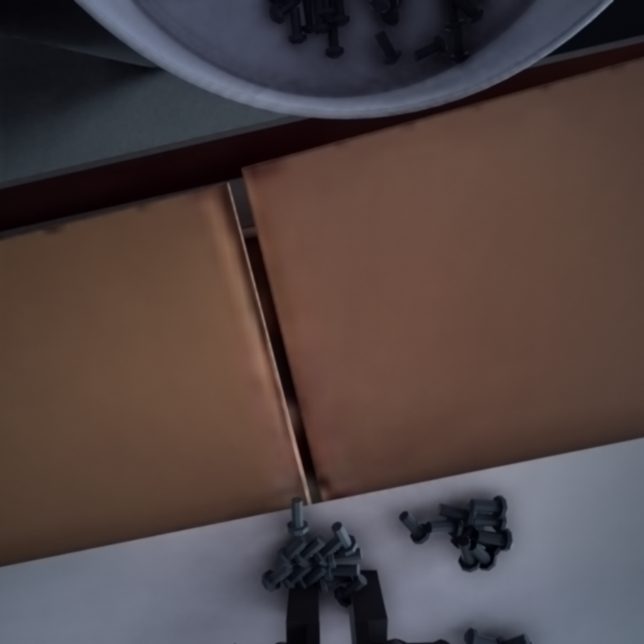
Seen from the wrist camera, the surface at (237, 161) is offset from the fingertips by 39mm to the left.
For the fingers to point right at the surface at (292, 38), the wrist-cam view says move up.
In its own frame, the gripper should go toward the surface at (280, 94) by 13mm to the left and 130mm up.
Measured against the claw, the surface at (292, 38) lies left.
